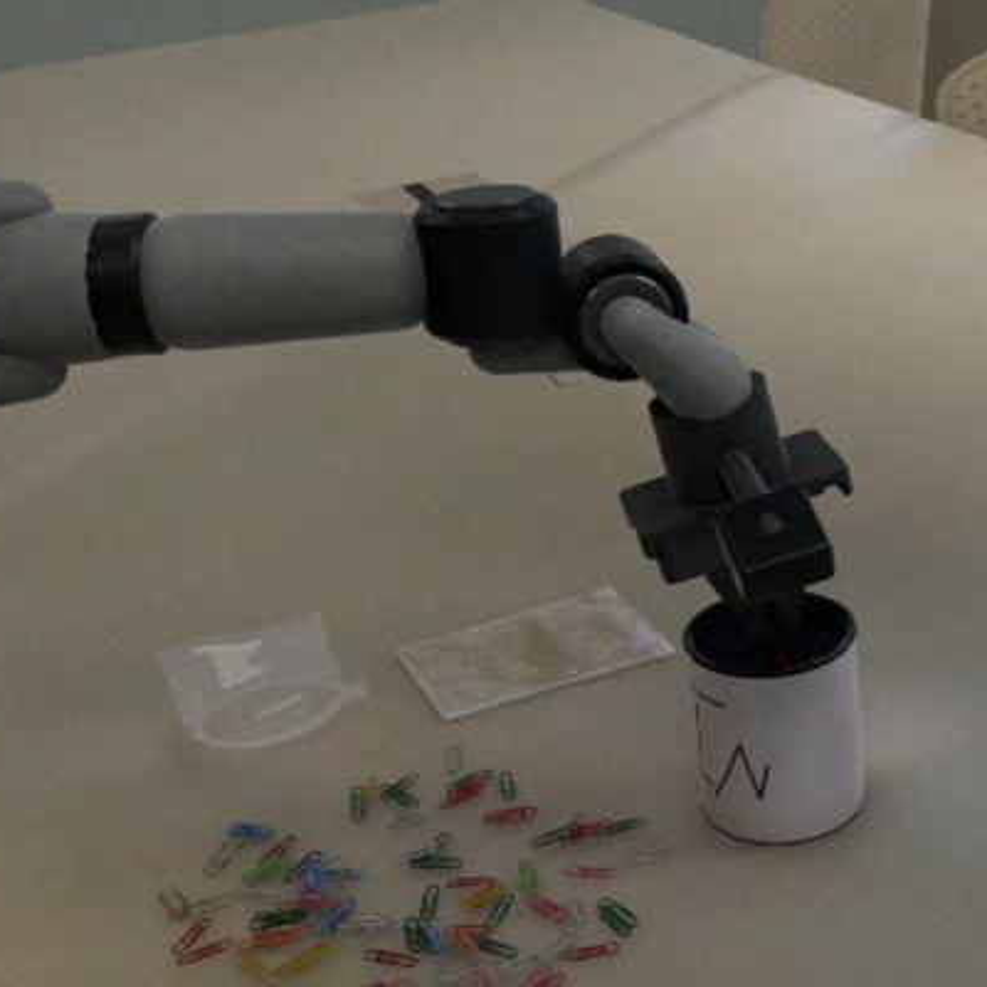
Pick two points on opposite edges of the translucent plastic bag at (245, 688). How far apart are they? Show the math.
Real span ~ 9.2 cm
Endpoints: (178, 705), (337, 665)
Span in the image = sqrt((337 - 178)**2 + (705 - 665)**2) = 164 px
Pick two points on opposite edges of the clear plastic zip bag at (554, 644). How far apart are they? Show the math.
Real span ~ 14.3 cm
Endpoints: (419, 684), (645, 618)
Span in the image = sqrt((645 - 419)**2 + (684 - 618)**2) = 235 px
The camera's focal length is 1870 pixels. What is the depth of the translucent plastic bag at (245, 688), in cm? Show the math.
Distance = focal length * real span / span in the image = 1870 * 9.2 / 164 = 104.9 cm
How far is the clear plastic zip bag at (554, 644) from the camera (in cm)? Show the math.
Distance = focal length * real span / span in the image = 1870 * 14.3 / 235 = 113.8 cm
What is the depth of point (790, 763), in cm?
89.3
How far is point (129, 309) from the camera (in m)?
0.813
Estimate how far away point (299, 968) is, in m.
0.859
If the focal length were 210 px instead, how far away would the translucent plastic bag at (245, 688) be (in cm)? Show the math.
Distance = focal length * real span / span in the image = 210 * 9.2 / 164 = 11.8 cm
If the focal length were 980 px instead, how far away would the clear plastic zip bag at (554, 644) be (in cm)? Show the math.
Distance = focal length * real span / span in the image = 980 * 14.3 / 235 = 59.6 cm
